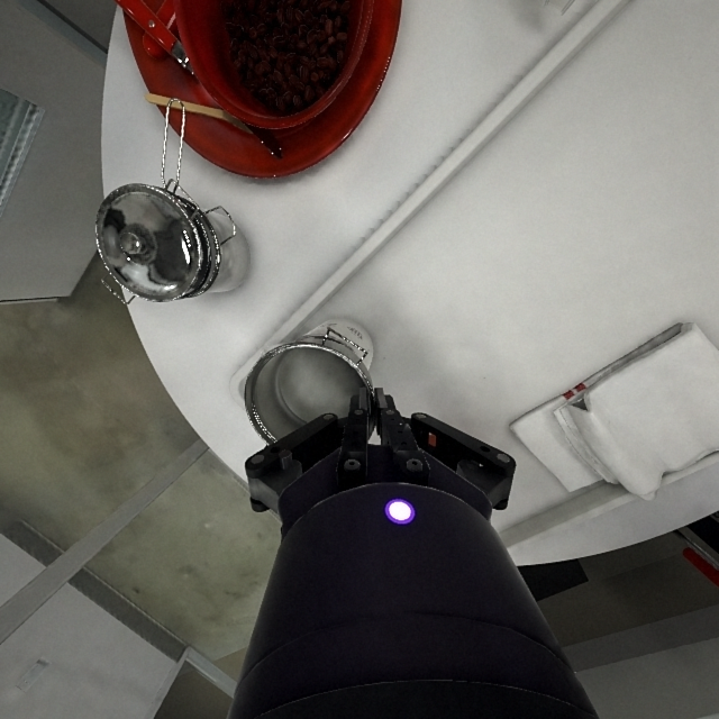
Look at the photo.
How far is it from the red bowl at pixel column 205, row 53 over to the white folded cloth at pixel column 612, row 416 in meters? 0.542 metres.
Has the silver lid at pixel column 149, row 254 got more than 0.4 metres of space between it and the camera? Reply YES or NO. NO.
From the viewpoint of this shot, is the white folded cloth at pixel column 612, row 416 under 0.2 metres away? Reply YES or NO. NO.
Can you tell me which is farther away, the red bowl at pixel column 205, row 53 or pixel column 56, row 124? Pixel column 56, row 124.
Relative to the camera, is pixel column 648, row 297 farther off than pixel column 53, row 212? Reply YES or NO. NO.
